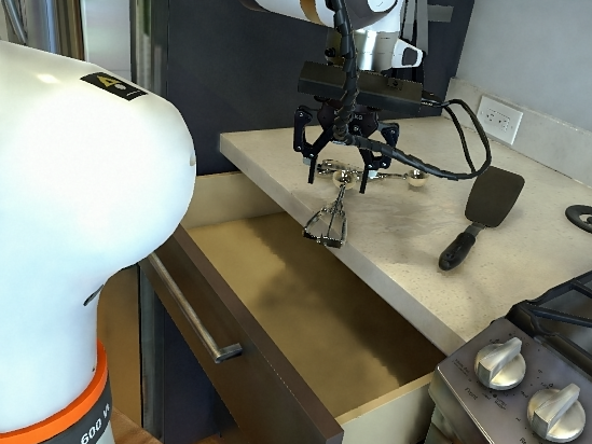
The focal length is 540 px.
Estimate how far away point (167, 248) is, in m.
0.83
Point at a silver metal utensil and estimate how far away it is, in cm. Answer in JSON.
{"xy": [345, 183], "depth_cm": 88.3}
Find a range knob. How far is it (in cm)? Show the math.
Pixel: (554, 413)
Edges: (528, 421), (584, 409)
Span in the image = sqrt((584 - 528)**2 + (421 - 409)**2) = 57 px
Real span ~ 5.4 cm
Depth = focal length * real span / span in the image = 540 * 5.4 / 57 = 51.2 cm
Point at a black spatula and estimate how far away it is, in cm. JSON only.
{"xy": [495, 194], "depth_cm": 91.3}
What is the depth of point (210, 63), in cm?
98.5
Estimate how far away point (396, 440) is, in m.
0.68
